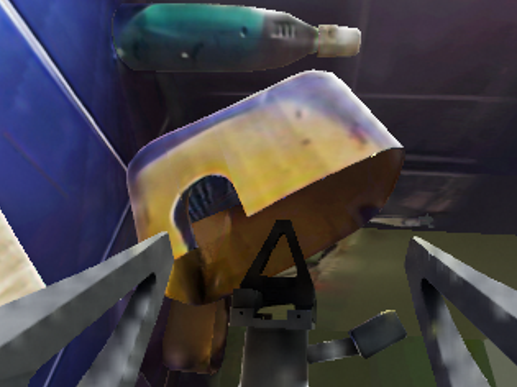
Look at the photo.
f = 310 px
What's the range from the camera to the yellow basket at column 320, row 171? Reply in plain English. Maybe 18.1 centimetres.
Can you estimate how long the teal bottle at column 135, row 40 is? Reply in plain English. It comes to about 22.6 centimetres.
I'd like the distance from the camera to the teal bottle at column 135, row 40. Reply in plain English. 33.6 centimetres or so.
